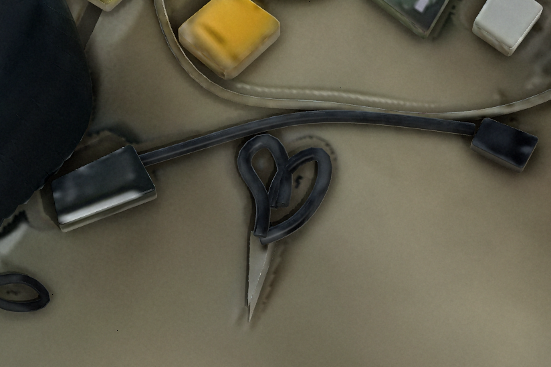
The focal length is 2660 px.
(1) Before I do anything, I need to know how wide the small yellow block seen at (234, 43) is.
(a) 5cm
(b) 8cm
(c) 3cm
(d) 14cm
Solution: a
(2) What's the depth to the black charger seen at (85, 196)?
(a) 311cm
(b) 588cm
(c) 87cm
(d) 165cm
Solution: d
